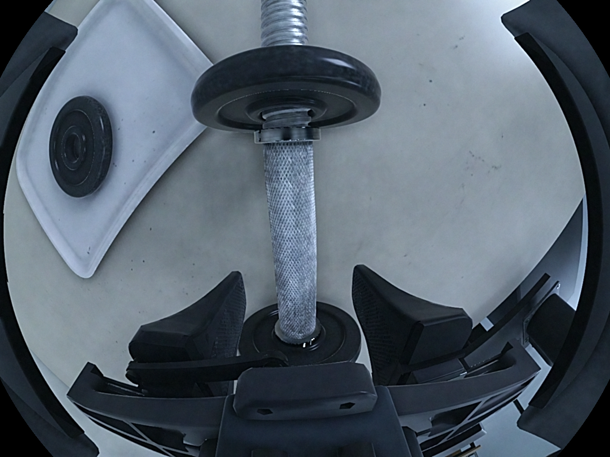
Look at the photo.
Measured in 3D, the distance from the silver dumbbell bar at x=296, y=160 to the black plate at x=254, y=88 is 1.7 inches.
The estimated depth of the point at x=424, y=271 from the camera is 8.0 inches.
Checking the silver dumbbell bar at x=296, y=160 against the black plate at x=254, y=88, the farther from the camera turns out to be the silver dumbbell bar.
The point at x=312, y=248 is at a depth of 5.0 inches.
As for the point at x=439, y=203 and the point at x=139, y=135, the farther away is the point at x=439, y=203.
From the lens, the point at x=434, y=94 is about 5.7 inches away.
